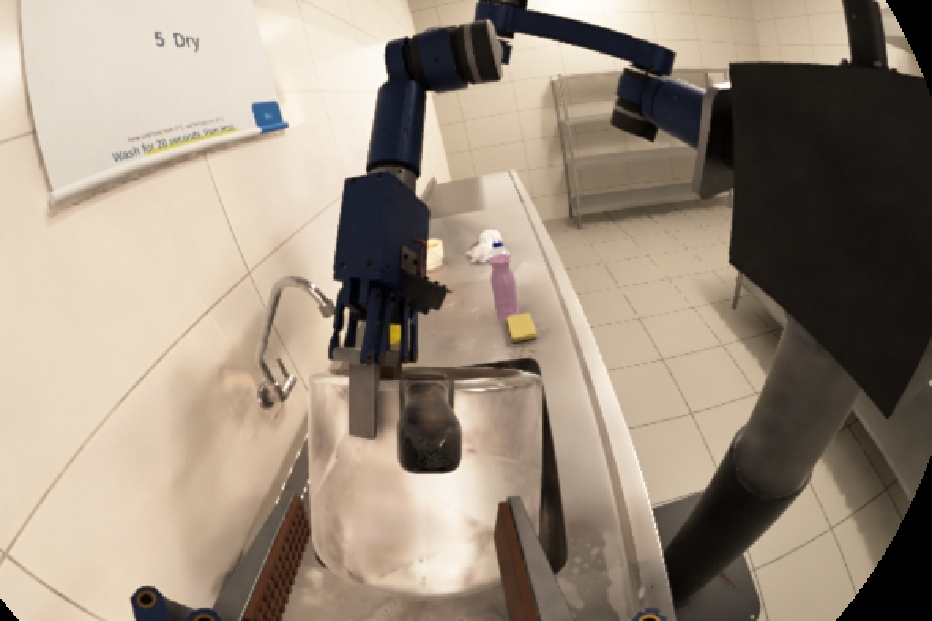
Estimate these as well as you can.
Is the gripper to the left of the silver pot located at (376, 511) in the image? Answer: No.
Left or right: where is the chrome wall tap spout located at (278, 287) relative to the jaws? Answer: Left.
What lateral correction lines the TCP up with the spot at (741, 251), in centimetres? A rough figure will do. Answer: 38 centimetres to the right.
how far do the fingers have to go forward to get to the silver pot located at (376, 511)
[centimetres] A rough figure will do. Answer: 11 centimetres.
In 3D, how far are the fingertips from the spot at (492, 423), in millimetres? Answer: 158 millimetres.
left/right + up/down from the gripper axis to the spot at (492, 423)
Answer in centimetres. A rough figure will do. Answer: 6 centimetres to the right, 5 centimetres down.
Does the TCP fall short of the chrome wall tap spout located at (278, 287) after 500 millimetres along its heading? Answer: No.
